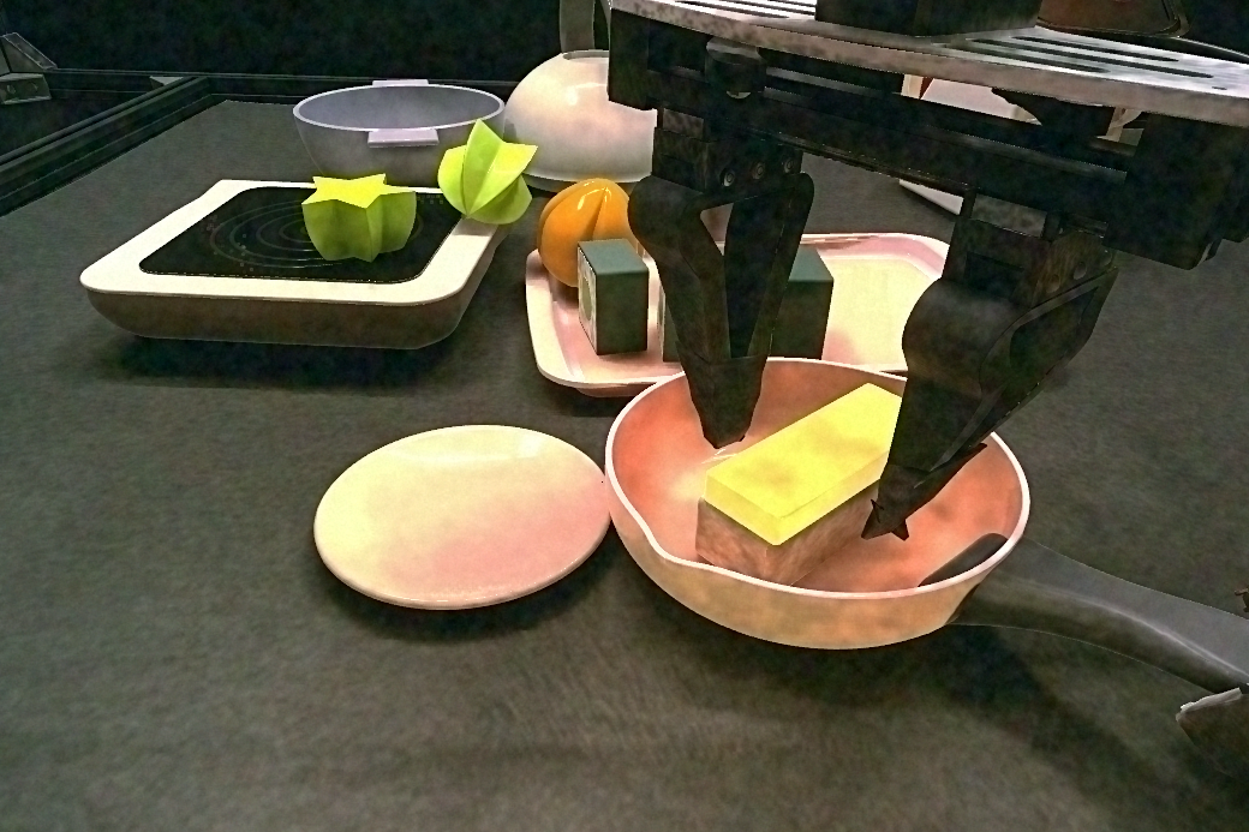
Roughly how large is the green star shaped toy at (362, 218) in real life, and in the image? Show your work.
Physical size ≈ 4.2 cm
Edge pixels: (305, 221), (415, 216)
Size in the image = √((415 - 305)² + (221 - 216)²) = 110 px
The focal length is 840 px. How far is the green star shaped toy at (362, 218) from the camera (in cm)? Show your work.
Distance = focal length · physical size / size in the image = 840 · 4.2 / 110 = 32.1 cm
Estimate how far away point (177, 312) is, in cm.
32.2
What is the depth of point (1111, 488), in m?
0.283
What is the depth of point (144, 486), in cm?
27.2
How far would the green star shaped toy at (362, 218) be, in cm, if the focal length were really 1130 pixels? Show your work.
Distance = focal length · physical size / size in the image = 1130 · 4.2 / 110 = 43.1 cm
